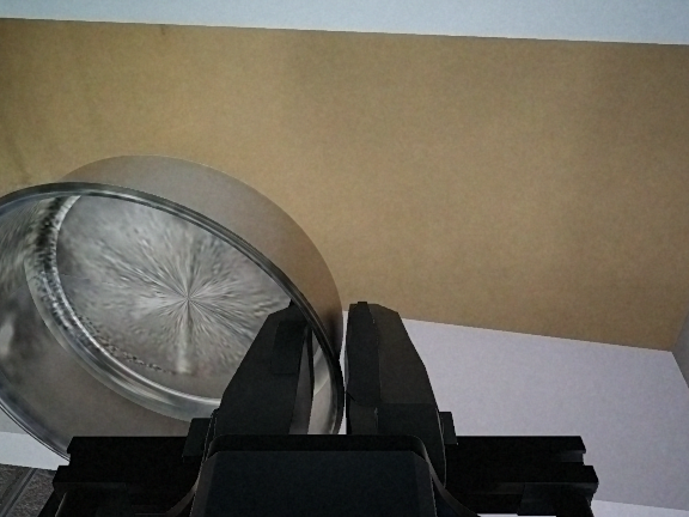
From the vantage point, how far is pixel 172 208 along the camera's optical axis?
4.44 inches

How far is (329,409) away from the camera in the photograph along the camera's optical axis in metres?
0.137

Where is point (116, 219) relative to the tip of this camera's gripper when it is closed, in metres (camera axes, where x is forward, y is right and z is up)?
(0.003, -0.054, 0.029)

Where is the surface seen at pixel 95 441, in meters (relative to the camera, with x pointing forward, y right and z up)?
(0.116, -0.048, -0.035)

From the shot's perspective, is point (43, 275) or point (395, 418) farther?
point (43, 275)

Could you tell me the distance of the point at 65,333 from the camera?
17.5cm

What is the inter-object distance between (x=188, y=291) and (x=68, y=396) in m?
0.048

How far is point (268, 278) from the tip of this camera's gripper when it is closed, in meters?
0.021

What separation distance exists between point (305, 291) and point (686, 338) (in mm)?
189

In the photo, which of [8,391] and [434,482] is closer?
[434,482]

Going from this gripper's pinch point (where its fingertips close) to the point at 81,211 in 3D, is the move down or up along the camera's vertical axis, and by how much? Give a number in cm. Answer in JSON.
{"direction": "up", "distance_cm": 3.1}

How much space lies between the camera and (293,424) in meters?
0.111

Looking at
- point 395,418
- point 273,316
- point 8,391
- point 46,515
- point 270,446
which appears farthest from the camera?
point 46,515

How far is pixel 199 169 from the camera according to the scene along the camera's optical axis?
0.133 m

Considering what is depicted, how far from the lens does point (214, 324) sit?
6.55 inches

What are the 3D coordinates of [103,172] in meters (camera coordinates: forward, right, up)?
(0.128, -0.051, 0.018)

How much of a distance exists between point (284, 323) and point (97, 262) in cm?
6.1

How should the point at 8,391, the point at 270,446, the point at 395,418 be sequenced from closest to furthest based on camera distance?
the point at 270,446 → the point at 395,418 → the point at 8,391

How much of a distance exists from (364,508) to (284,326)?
67mm

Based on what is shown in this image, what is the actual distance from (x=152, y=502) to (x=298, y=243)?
5.9cm

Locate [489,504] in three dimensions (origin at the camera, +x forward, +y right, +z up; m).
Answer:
(0.111, 0.027, -0.045)

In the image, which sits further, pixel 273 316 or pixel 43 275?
pixel 43 275

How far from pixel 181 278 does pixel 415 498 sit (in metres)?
0.105

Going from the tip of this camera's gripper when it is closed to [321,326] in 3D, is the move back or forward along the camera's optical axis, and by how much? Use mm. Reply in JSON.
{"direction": "back", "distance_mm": 28}

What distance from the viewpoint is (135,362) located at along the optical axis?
18.0 cm

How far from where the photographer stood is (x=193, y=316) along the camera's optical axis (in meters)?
0.166

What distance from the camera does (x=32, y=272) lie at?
16.3 centimetres
